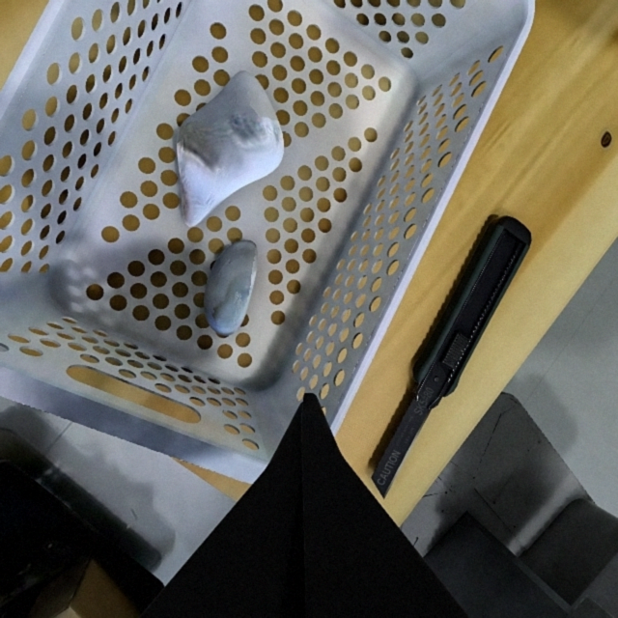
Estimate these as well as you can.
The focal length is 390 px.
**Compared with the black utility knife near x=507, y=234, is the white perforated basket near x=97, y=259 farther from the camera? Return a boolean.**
False

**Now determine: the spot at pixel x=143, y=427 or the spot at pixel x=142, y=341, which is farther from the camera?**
The spot at pixel x=142, y=341

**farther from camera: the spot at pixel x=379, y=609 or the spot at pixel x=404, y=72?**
The spot at pixel x=404, y=72

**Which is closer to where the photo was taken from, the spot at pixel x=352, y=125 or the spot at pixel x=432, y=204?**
The spot at pixel x=432, y=204

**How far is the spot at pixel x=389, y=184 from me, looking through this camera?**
Approximately 24.2 centimeters

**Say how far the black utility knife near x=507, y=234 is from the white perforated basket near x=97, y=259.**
Approximately 28.2 centimeters

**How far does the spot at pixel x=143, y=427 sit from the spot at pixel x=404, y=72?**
Approximately 27.1 centimeters

